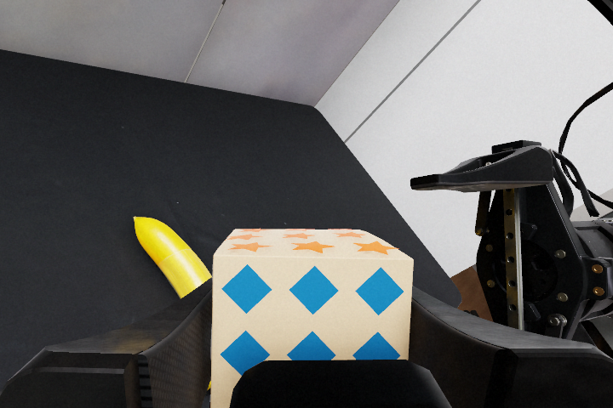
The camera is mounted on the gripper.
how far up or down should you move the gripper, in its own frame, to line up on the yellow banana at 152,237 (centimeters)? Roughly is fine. down by 5 cm
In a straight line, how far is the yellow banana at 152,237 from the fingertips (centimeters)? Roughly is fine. roughly 25 cm
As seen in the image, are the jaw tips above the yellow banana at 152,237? no
